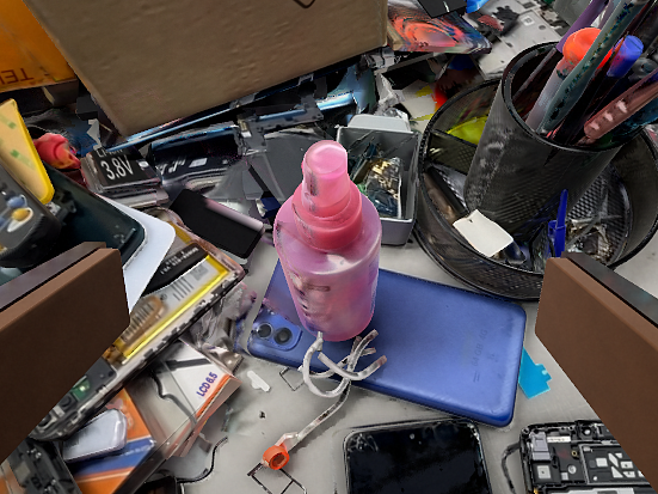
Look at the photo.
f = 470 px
Operator: From the pink spray bottle at pixel (331, 276), how far is the black battery at pixel (121, 163)?
(A) 182 mm (B) 365 mm
Robot: A
Operator: Need depth of the pink spray bottle at pixel (331, 276) from the camera.
(A) 111 mm (B) 62 mm (C) 353 mm (D) 198 mm
Robot: D
Operator: From where this photo was taken, how far away is the spot at (552, 148)?
(A) 228 mm (B) 146 mm
Robot: A
Operator: Which has the lower depth value, the spot at (48, 1) or the black battery at pixel (121, 163)?
(A) the black battery at pixel (121, 163) (B) the spot at (48, 1)
Robot: B
Operator: Compute the depth of the spot at (466, 349) in camera coordinates.
(A) 130 mm (B) 584 mm (C) 275 mm
Robot: C
